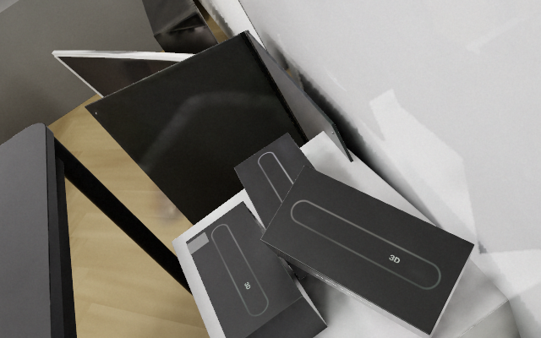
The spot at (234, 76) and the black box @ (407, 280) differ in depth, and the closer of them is the black box @ (407, 280).
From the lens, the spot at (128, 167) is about 2205 mm away.
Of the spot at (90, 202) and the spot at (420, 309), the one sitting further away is the spot at (90, 202).
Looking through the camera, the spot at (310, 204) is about 570 mm away.
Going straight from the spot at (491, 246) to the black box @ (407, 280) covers 87 mm.
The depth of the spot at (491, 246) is 485 mm.
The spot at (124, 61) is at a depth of 1693 mm.
